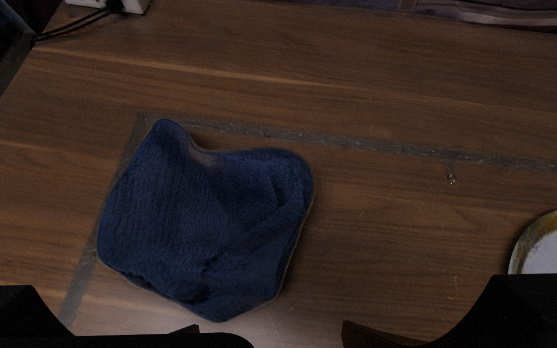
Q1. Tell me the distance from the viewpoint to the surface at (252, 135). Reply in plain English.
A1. The camera sees the surface at (252, 135) at a depth of 41.2 cm.

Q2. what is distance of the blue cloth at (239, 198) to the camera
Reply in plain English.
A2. From where the picture was taken, the blue cloth at (239, 198) is about 31.2 cm away.

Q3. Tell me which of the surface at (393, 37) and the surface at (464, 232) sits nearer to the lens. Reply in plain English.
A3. Of the surface at (393, 37) and the surface at (464, 232), the lower depth value goes to the surface at (464, 232).

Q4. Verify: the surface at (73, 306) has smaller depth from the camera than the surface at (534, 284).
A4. Nope.

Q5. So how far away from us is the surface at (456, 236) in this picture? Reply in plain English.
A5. From where the picture was taken, the surface at (456, 236) is about 36.3 cm away.

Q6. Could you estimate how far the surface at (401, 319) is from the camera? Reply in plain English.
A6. The range from the camera to the surface at (401, 319) is 32.5 cm.

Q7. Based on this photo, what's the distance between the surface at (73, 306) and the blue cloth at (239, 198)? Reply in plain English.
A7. The 3D distance between the surface at (73, 306) and the blue cloth at (239, 198) comes to 22.5 cm.

